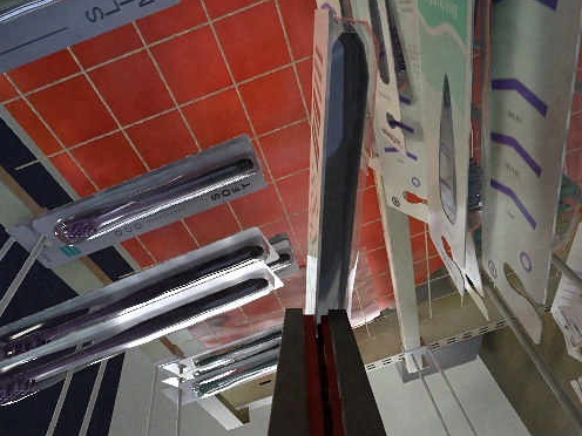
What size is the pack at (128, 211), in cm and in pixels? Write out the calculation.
Physical size ≈ 20.9 cm
Opposite edges: (49, 241), (258, 163)
Size in the image = sqrt((258 - 49)^2 + (241 - 163)^2) = 223 px
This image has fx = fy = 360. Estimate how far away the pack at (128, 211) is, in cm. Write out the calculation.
Distance from the camera = focal length * physical size / size in the image = 360 * 20.9 / 223 = 33.7 cm
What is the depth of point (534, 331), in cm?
14.6
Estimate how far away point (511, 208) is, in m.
0.139
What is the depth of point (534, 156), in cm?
11.3
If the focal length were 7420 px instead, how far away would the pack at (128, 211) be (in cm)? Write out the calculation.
Distance from the camera = focal length * physical size / size in the image = 7420 * 20.9 / 223 = 695.4 cm
